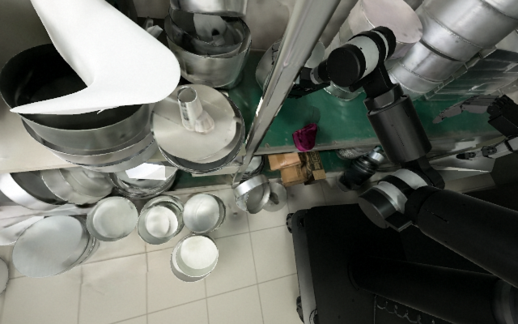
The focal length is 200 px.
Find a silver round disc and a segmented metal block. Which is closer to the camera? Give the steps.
Silver round disc: at (184, 134), depth ~ 47.5 cm
Segmented metal block: at (477, 83), depth ~ 93.3 cm
Compare the depths: 47.5 < 93.3
Closer: silver round disc
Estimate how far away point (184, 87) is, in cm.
38.5
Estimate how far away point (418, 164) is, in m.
0.375
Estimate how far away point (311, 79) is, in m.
0.511
